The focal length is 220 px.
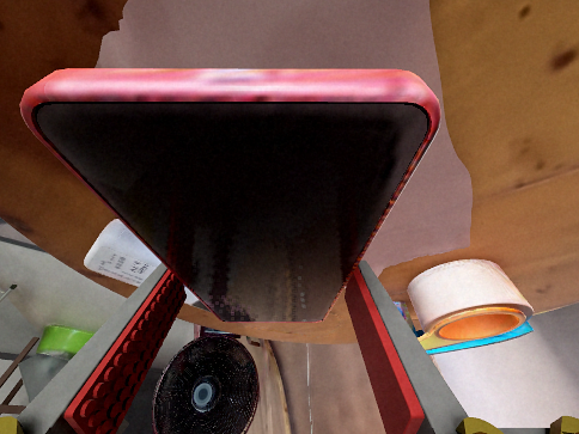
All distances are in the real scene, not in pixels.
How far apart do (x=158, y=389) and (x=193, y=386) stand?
106mm

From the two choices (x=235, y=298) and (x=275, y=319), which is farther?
(x=275, y=319)

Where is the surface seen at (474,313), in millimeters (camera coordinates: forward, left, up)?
(204, -165, -87)

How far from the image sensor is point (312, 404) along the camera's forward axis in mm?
1046

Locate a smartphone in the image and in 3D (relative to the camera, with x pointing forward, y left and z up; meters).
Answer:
(203,184), at (0.052, 0.020, 0.008)

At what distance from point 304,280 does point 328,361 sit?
1142 mm

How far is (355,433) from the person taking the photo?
831mm

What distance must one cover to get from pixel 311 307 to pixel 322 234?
8.3 centimetres

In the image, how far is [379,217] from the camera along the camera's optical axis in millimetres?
64

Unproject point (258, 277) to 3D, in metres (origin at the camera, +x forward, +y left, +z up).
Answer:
(0.099, 0.014, -0.027)

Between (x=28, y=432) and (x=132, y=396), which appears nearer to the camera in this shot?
(x=28, y=432)

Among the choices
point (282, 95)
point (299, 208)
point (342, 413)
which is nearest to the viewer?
point (282, 95)

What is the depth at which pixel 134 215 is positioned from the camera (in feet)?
0.20

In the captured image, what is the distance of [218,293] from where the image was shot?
0.12 metres

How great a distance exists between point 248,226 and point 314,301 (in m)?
0.08

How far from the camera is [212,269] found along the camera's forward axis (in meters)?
0.09

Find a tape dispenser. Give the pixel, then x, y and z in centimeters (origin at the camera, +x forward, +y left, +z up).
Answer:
(464, 294), at (21.1, -16.2, -7.2)

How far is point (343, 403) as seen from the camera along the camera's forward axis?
2.977 ft

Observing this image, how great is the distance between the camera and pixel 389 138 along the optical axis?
0.141ft
